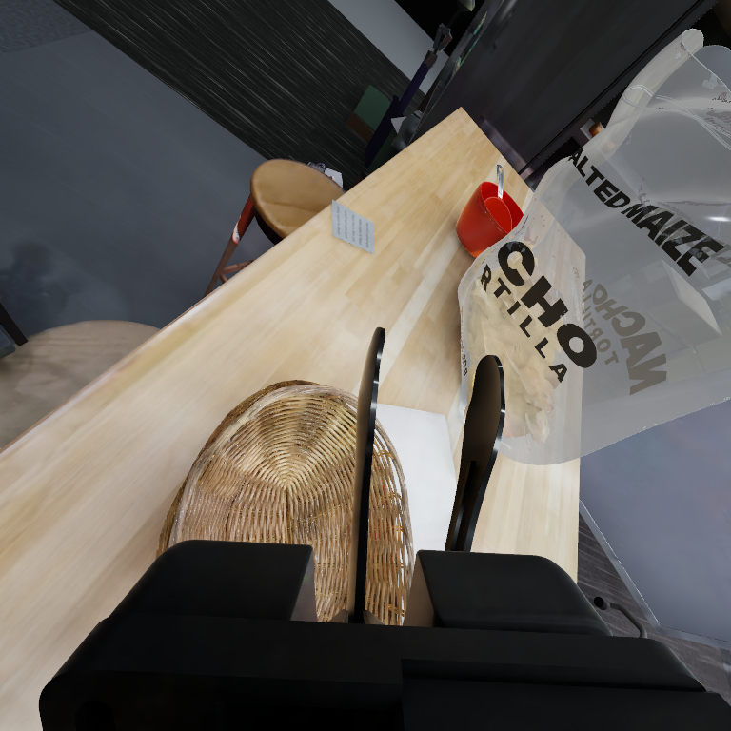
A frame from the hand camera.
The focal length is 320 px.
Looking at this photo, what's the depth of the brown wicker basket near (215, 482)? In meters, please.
0.218 meters
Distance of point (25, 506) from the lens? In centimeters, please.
20.4 centimeters
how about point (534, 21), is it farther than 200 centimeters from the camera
no
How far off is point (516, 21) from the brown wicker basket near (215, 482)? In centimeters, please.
134.9 centimeters
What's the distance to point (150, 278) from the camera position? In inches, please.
48.9 inches
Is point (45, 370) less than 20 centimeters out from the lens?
no
